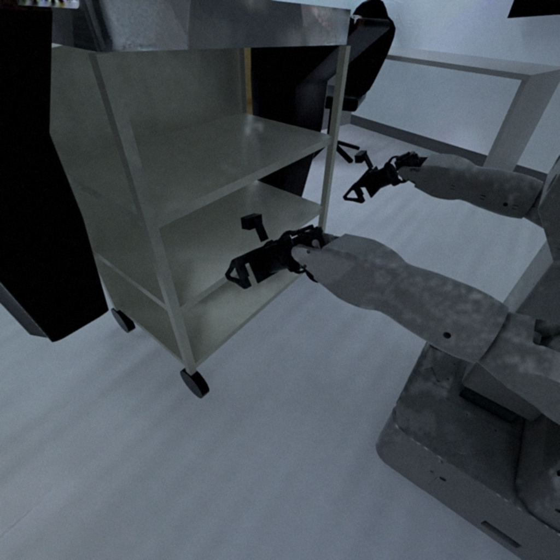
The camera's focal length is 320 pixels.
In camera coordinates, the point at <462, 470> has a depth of 697mm.
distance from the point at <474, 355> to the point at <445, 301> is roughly 82mm
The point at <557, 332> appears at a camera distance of 431mm.
